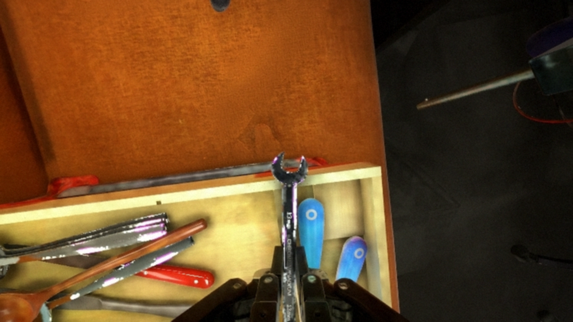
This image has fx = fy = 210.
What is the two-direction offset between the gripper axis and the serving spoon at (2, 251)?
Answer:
Left by 28.1 centimeters; down by 1.5 centimeters
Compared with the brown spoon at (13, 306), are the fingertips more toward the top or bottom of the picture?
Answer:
Top
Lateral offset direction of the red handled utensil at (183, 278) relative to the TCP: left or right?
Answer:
Left
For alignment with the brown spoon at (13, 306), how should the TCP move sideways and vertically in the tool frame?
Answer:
Left by 26.5 centimeters; down by 6.5 centimeters
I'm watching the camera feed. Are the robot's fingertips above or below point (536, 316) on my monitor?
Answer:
Above
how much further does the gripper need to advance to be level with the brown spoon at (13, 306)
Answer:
About 2.5 centimeters
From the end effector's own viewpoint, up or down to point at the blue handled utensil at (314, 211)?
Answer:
Up
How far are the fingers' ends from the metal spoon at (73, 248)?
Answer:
About 19.5 centimeters
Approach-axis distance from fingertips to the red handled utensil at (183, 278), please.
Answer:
About 3.3 centimeters
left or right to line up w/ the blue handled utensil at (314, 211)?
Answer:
Right
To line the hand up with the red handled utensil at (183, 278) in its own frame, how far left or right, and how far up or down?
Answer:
Left by 10.4 centimeters; down by 4.1 centimeters
